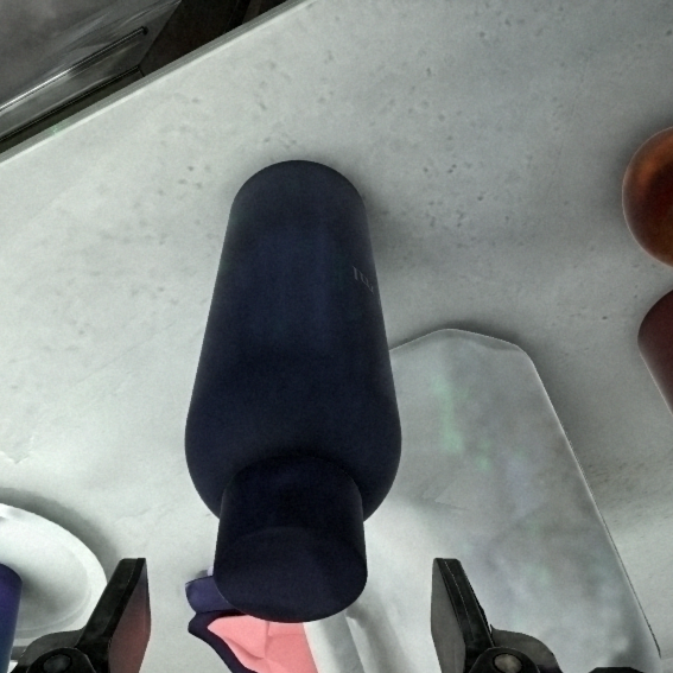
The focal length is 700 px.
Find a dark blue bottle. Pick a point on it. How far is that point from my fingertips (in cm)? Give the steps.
Where the fingertips would meet: pixel (291, 572), depth ≈ 18.8 cm
Dark blue bottle: pixel (311, 298), depth ≈ 24.3 cm
Forward = object depth - fingertip depth = 24.3 - 18.8 = 5.5 cm
Right of the fingertips ≈ 0.6 cm
Down from the fingertips ≈ -7.7 cm
Distance = √(forward² + right² + down²) = √(5.5² + 0.6² + (-7.7)²) = 9.5 cm
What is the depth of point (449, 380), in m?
0.360
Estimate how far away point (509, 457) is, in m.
0.315
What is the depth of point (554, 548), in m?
0.277
